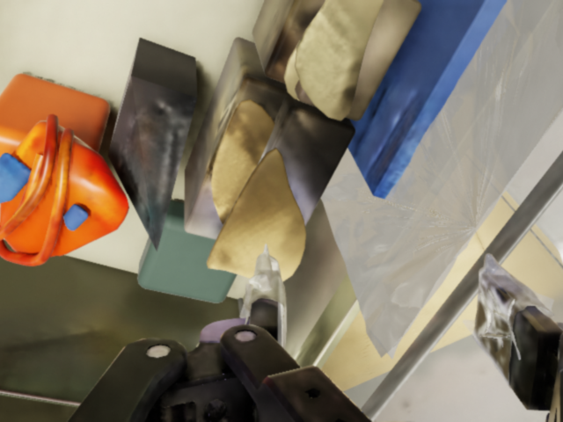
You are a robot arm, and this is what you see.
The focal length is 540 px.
> the point at column 100, row 83 or the point at column 327, row 152 nearer to camera
point at column 327, row 152
> Depth reading at the dark wedge-shaped container seen at column 149, row 118? In inches, please. Roughly is fine. Digits only.
14
> depth of the point at column 270, row 139
In inches, please. Roughly is fine. Digits only.
14
